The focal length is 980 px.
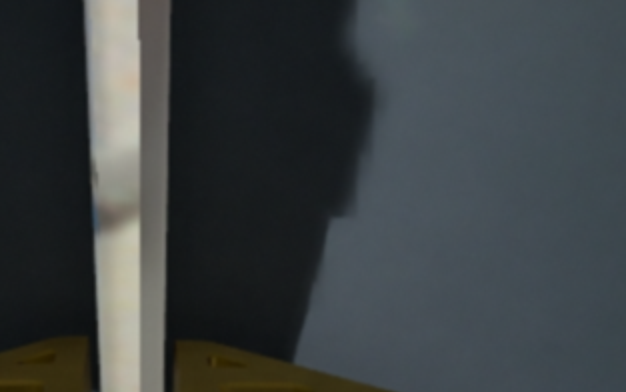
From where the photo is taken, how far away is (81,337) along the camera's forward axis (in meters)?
0.12

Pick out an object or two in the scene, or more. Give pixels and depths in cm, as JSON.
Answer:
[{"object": "long wooden stick", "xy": [123, 7], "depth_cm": 9.2}]

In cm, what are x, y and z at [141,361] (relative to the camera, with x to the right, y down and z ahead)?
(-2.2, 2.1, 12.5)

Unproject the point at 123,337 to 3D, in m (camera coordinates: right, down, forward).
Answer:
(-0.024, 0.018, 0.122)

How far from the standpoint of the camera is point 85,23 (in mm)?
94

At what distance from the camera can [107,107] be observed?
0.10m

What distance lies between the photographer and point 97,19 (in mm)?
93

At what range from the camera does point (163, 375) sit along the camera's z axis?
13.0 cm

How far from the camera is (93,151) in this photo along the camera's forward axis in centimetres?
10.4

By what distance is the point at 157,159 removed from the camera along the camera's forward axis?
0.344 feet

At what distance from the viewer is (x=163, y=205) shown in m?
0.11

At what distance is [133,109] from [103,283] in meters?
0.03
